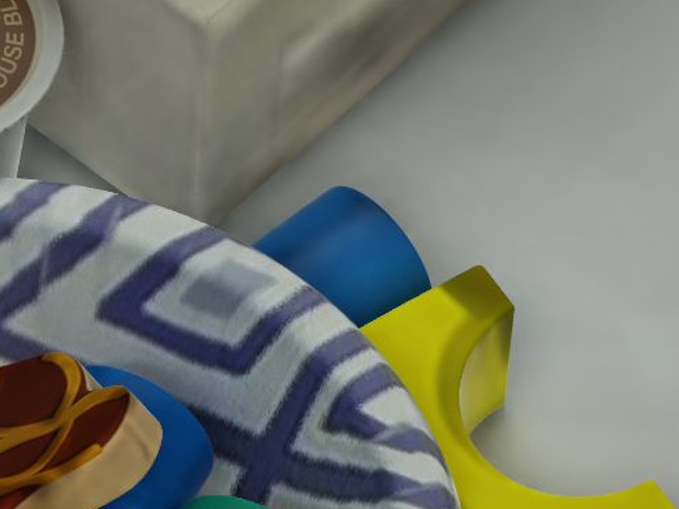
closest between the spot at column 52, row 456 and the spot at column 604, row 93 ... The spot at column 52, row 456.
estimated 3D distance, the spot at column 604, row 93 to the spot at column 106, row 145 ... 9.3 cm.
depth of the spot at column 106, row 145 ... 80.4 cm.
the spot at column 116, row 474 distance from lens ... 71.2 cm.
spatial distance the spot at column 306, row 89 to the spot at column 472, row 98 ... 3.8 cm.
